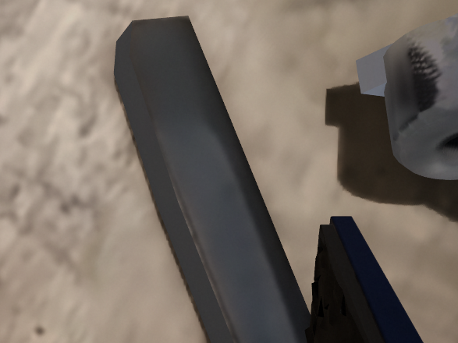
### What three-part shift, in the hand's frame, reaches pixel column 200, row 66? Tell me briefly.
22 millimetres to the right, 15 millimetres up and 67 millimetres forward.

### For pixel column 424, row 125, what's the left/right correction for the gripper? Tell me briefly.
Best guess: 69 millimetres to the right.

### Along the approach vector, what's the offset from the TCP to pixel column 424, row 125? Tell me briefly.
44 millimetres from the fingertips.

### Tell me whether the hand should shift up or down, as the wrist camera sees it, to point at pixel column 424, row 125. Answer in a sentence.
Nudge it up.

